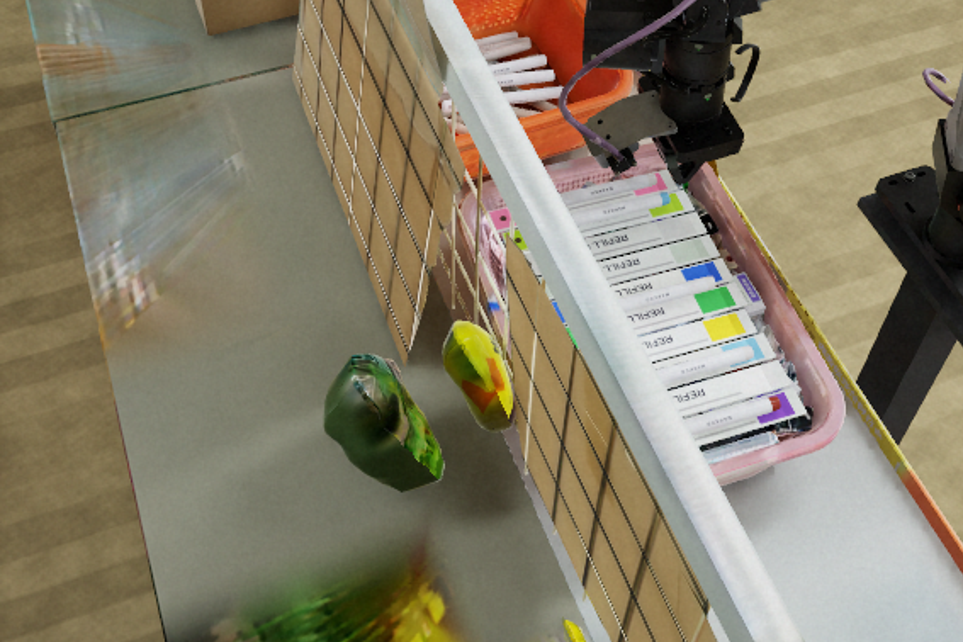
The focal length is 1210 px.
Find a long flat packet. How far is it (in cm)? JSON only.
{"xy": [610, 243], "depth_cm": 111.8}
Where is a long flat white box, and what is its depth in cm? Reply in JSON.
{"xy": [639, 262], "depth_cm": 110.6}
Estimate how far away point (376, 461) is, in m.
0.967
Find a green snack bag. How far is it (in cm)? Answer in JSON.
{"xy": [354, 418], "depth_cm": 95.7}
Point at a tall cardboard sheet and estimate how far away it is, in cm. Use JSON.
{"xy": [357, 11], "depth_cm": 105.9}
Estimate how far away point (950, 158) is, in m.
1.091
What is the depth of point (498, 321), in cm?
104.9
